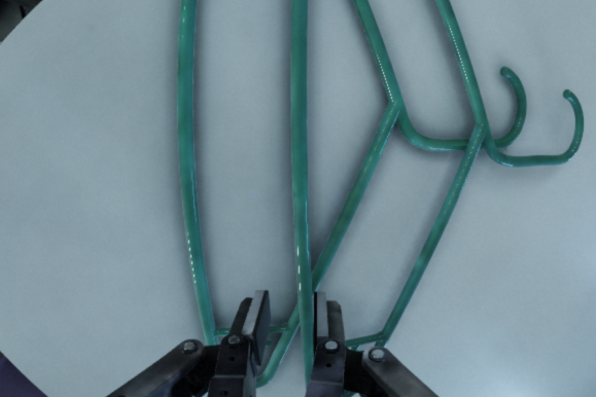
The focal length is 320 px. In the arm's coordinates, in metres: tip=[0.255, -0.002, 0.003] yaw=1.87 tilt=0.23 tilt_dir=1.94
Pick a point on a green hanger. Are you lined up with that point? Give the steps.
Green hanger: pixel (458, 180)
Spot straight below the gripper: (285, 273)
Error right in the image ≈ 0.109 m
Error up in the image ≈ 0.057 m
Image right, in the arm's axes = (cos(yaw), sin(yaw)) = (cos(1.87), sin(1.87)) = (-0.295, 0.956)
Image up, in the arm's axes = (-sin(yaw), cos(yaw)) = (-0.956, -0.295)
Move = error right × image right + error up × image up = 0.109 × (-0.295, 0.956) + 0.057 × (-0.956, -0.295) = (-0.087, 0.087) m
Target = tip + move = (0.255, -0.002) + (-0.087, 0.087) = (0.168, 0.085) m
Distance to move = √((-0.087)² + 0.087²) = 0.123 m
Lined up (within 0.02 m)? 0.123 ≥ 0.02, so no
